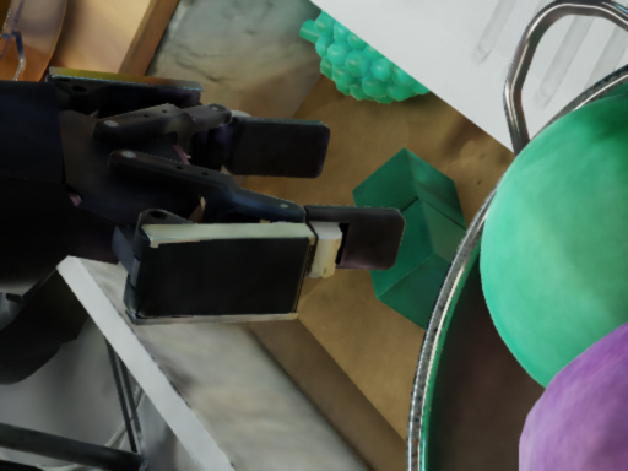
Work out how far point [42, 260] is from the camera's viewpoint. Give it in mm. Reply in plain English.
The depth is 596mm.
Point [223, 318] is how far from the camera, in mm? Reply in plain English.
591mm.
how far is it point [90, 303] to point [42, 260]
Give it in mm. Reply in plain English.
I get 154mm.
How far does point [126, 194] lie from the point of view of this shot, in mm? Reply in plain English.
Roughly 601mm from the viewpoint.
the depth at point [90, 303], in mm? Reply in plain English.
I'd say 749mm.
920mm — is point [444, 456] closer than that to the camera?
yes
